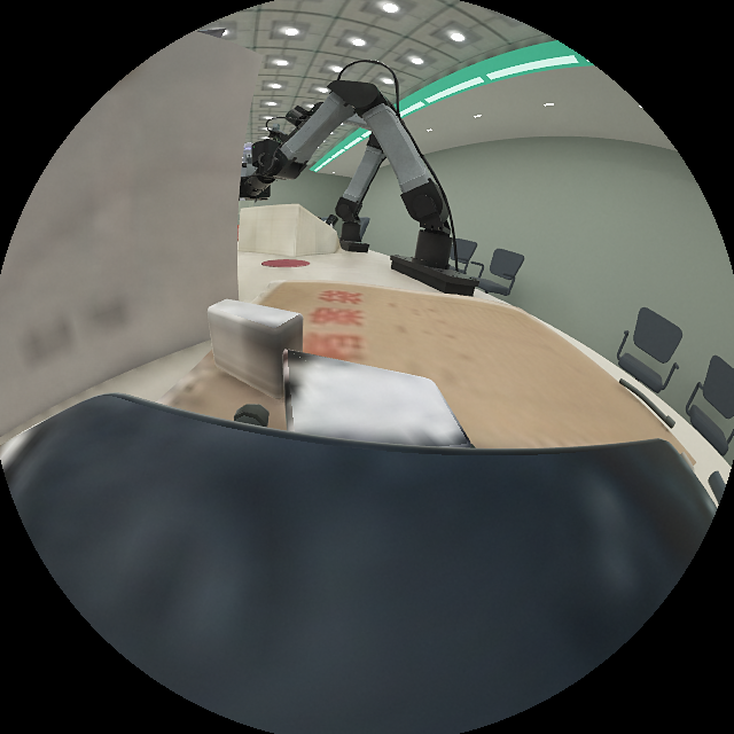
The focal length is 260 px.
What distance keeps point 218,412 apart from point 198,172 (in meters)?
0.138

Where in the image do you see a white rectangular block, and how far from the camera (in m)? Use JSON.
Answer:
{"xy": [256, 364], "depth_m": 0.103}

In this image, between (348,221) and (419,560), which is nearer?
(419,560)

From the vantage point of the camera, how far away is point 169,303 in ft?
0.403

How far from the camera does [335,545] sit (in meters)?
0.029

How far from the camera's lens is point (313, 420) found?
0.066 meters

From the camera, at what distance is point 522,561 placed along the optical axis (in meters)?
0.026

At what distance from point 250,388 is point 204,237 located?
0.101 meters

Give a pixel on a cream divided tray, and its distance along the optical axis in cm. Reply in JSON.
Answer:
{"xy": [282, 239], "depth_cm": 52.0}

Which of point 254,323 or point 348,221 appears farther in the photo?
point 348,221

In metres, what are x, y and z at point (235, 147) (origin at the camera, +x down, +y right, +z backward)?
(-0.141, -0.084, -0.110)

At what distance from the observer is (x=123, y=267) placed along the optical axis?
8.9 centimetres

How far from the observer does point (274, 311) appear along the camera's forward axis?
10.8 cm

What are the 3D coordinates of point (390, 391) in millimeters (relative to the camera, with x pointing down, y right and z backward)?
(8, 7, -82)

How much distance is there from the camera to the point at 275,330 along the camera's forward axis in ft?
0.301

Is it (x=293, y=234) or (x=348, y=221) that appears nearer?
(x=293, y=234)

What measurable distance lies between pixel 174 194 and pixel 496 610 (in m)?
0.194

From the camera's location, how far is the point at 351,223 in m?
0.743

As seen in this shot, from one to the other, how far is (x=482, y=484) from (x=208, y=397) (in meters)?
0.112
